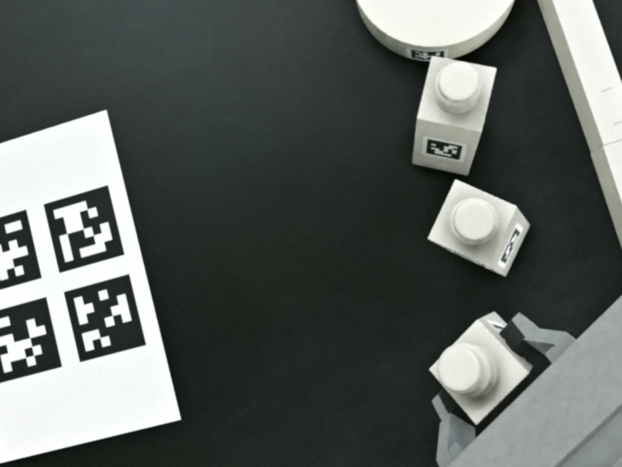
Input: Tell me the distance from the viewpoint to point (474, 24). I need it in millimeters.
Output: About 382 mm
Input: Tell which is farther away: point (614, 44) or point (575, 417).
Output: Point (614, 44)
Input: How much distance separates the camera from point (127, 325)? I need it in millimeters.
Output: About 443 mm
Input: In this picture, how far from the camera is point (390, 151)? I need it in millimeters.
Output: About 418 mm
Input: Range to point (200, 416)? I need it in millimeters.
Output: About 433 mm
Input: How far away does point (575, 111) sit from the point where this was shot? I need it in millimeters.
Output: About 400 mm
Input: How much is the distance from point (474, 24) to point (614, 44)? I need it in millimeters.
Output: About 89 mm
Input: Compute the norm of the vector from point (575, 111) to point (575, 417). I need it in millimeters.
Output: About 208 mm
